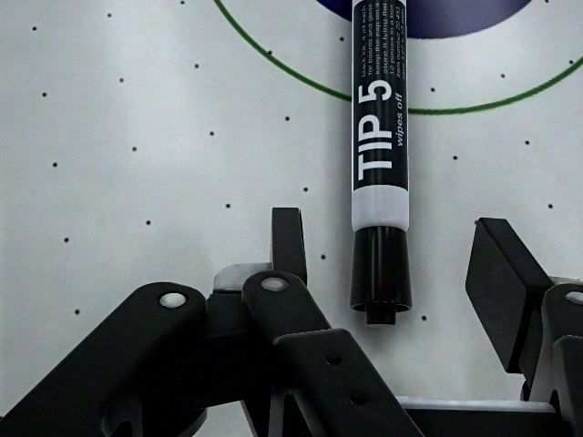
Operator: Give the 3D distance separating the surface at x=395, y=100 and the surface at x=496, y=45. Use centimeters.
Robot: About 5.4cm.
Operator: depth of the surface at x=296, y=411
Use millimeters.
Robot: About 104mm.
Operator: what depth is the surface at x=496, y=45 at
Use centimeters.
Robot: About 23.6cm.
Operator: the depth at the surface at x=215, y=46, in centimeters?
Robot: About 23.1cm.
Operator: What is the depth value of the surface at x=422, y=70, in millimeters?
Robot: About 232mm.
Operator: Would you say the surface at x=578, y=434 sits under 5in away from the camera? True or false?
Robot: True.
